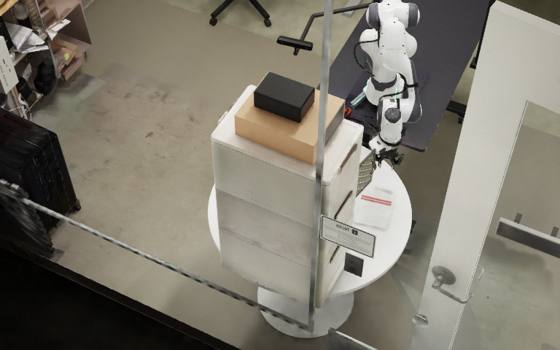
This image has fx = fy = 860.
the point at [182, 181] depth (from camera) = 494 centimeters.
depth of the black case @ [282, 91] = 295 centimeters.
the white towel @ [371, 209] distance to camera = 386 centimeters.
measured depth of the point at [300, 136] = 292 centimeters.
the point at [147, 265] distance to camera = 457 centimeters.
